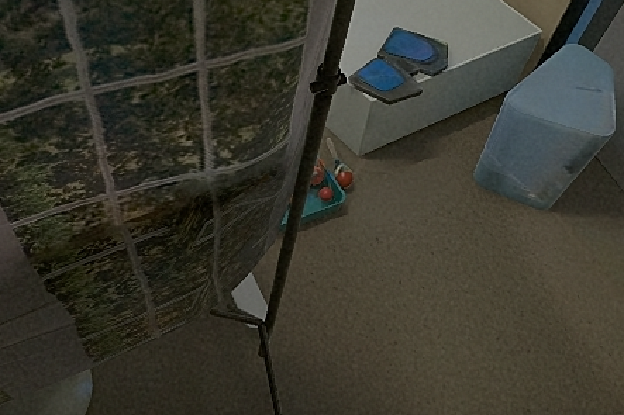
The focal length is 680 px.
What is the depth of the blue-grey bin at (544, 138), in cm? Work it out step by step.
True size ≈ 48.9 cm
Edges: (493, 192), (605, 62)
Size in pixels = sqrt((605 - 493)^2 + (192 - 62)^2) = 172 px
Depth = focal length * true size / size in pixels = 680 * 48.9 / 172 = 193.3 cm
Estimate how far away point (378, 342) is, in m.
1.79
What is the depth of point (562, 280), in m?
1.93
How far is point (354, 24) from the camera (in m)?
2.03
